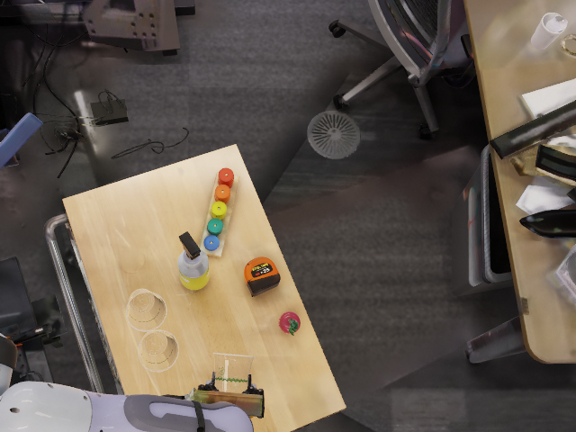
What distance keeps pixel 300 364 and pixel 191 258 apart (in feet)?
1.23

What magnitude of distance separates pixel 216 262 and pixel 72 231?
362 millimetres

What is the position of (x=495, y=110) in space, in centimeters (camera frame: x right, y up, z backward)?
(63.7, 32.5, -204.6)

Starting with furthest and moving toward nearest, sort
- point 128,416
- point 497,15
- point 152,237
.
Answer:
point 497,15 > point 152,237 > point 128,416

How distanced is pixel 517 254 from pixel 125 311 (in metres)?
1.09

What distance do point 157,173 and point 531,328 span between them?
1.08 metres

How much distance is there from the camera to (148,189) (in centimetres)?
165.1

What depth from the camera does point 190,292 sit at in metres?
1.57

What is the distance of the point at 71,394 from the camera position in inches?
37.62

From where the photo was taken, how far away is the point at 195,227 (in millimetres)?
1629

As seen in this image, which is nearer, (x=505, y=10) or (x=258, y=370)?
(x=258, y=370)

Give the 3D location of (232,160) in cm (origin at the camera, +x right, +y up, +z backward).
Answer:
(-14.1, 14.1, -170.1)

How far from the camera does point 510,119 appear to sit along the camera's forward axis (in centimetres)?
204.0

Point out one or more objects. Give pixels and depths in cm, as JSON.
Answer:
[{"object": "spray bottle", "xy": [197, 278], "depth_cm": 147.7}, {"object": "clear cup", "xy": [165, 354], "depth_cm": 143.0}, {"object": "red radish", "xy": [291, 322], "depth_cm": 146.8}]

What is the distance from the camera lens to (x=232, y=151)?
5.611 feet

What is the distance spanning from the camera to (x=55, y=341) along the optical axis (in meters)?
1.67

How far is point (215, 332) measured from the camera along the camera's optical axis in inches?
60.79
